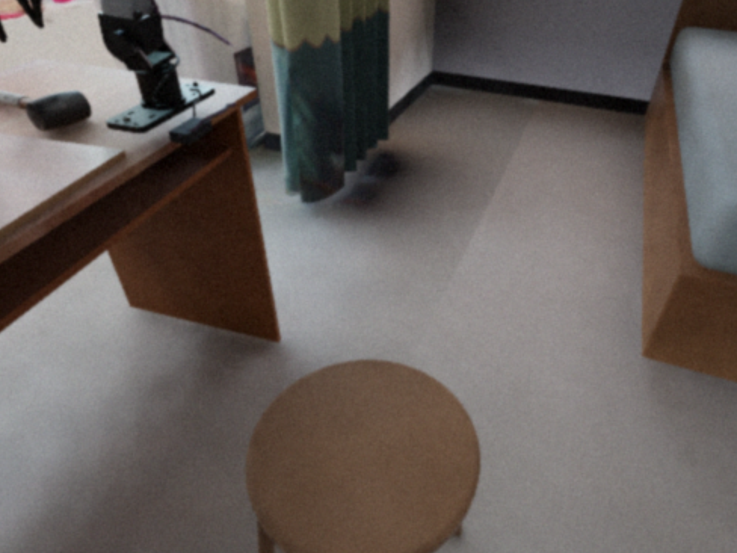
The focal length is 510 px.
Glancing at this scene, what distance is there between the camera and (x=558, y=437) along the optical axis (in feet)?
3.971

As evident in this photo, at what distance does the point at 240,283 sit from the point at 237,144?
1.344 ft

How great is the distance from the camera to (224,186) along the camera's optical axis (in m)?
1.190

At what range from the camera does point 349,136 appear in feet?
6.595

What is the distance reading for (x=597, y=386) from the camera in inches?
52.20

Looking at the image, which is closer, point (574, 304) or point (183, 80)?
point (183, 80)

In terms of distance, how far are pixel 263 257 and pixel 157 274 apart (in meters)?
0.376

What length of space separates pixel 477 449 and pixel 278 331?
871mm

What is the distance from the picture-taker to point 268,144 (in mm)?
2474

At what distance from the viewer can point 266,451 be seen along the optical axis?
704 millimetres

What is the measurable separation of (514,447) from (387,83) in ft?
5.271

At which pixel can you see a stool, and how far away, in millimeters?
[367, 435], 716 millimeters

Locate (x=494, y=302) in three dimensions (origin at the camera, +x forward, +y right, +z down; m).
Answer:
(1.591, 0.401, 0.084)

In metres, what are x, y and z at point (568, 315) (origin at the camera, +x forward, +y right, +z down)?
(1.540, 0.621, 0.120)

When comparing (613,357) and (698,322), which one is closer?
(698,322)

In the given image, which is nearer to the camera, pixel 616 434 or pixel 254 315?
pixel 616 434

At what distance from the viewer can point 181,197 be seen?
125.6cm

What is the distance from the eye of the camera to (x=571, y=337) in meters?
1.465

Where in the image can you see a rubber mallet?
(61,106)
